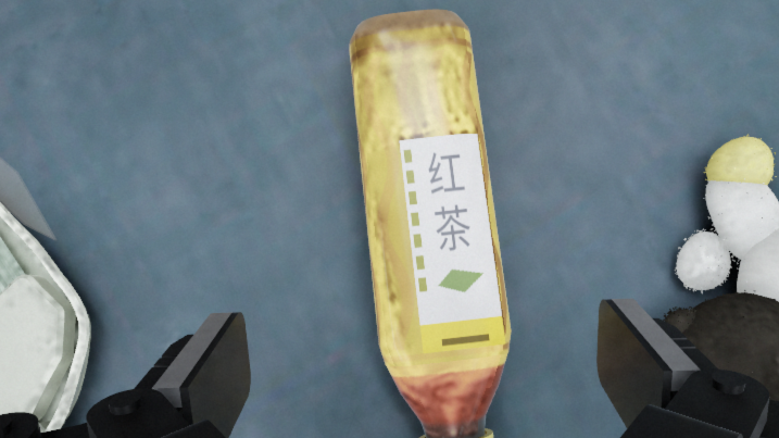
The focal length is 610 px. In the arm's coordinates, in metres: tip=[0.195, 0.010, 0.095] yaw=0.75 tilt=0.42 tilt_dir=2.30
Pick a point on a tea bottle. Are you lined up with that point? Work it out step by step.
Tea bottle: at (423, 208)
Where the gripper would land: (418, 325)
Offset right in the picture ≈ 0.004 m
Offset up in the picture ≈ 0.048 m
Picture right, in the arm's axes = (cos(yaw), sin(yaw)) = (cos(0.75), sin(0.75)) = (0.732, 0.682)
Picture up, in the arm's axes = (-sin(yaw), cos(yaw)) = (-0.682, 0.732)
Move = offset right × picture right + offset up × picture up = 0.004 × (0.732, 0.682) + 0.048 × (-0.682, 0.732) = (-0.030, 0.038) m
Target = tip + move = (0.195, 0.010) + (-0.030, 0.038) = (0.165, 0.048) m
Length of the move = √((-0.030)² + 0.038²) = 0.048 m
Lined up (within 0.02 m)? 0.048 ≥ 0.02, so no
